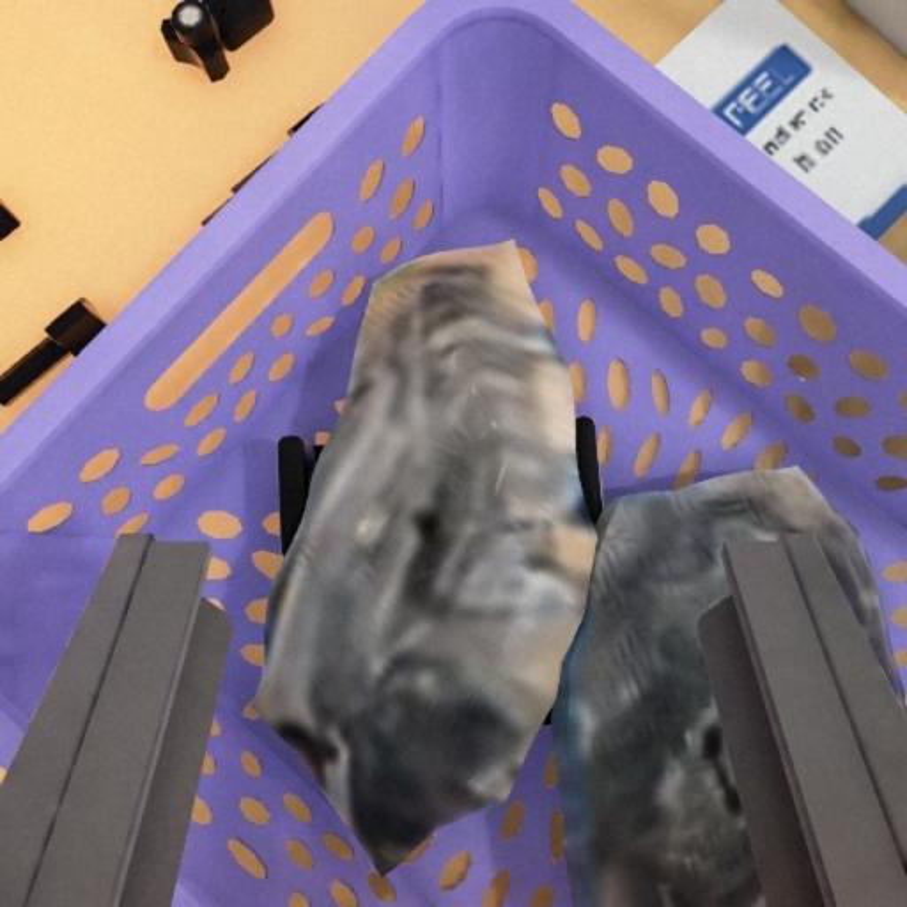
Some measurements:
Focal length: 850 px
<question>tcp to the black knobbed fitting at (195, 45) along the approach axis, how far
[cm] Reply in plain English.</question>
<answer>Measured along the approach axis, the fingertips are short of the black knobbed fitting at (195, 45) by 16 cm.</answer>
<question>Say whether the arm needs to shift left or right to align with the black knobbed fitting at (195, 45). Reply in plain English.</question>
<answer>With the gripper as reference, the black knobbed fitting at (195, 45) sits to the left.</answer>
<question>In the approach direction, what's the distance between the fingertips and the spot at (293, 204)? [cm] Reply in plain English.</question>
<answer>Projected onto the approach axis, the distance from the fingertips to the spot at (293, 204) comes to 8 cm.</answer>
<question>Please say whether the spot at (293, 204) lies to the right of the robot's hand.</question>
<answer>no</answer>
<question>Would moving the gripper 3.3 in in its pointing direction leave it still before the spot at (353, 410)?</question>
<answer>no</answer>
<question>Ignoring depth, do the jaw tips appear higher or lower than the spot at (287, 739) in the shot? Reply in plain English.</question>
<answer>The jaw tips are higher in the shot.</answer>
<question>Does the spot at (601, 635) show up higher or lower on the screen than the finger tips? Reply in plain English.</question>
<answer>The spot at (601, 635) is lower in the photo.</answer>
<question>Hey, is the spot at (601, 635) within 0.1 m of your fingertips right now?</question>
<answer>yes</answer>
